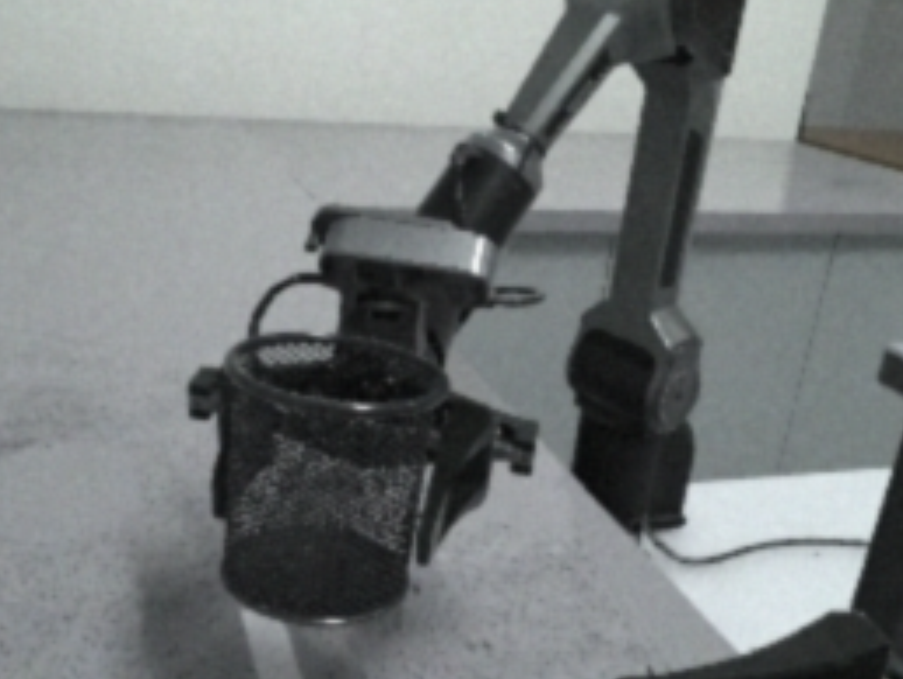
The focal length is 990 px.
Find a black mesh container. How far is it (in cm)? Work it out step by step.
Position in the image: (365, 600)
Edge pixels: (333, 626), (338, 333)
Size in the image = √((338 - 333)² + (626 - 333)²) = 293 px
Real size ≈ 12.8 cm
Depth = focal length · real size / size in the image = 990 · 12.8 / 293 = 43.2 cm
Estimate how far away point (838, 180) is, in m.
1.988
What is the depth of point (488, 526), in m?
0.618
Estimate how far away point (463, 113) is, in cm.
220.7
